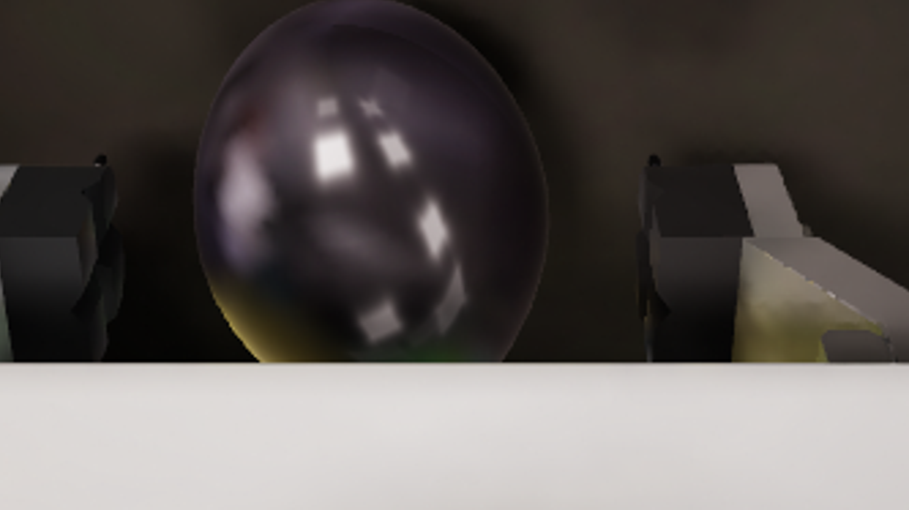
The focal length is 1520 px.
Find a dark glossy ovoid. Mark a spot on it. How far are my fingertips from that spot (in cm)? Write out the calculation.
Where the fingertips would meet: pixel (378, 217), depth ≈ 17.1 cm
Dark glossy ovoid: pixel (386, 255), depth ≈ 15.2 cm
Ahead = object depth - fingertip depth = 15.2 - 17.1 = -1.9 cm
Right of the fingertips ≈ 0.2 cm
Down from the fingertips ≈ 0.1 cm
Distance = √(ahead² + right² + down²) = √((-1.9)² + 0.2² + 0.1²) = 1.9 cm
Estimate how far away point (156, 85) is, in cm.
19.3
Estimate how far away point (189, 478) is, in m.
0.11
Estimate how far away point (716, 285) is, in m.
0.15
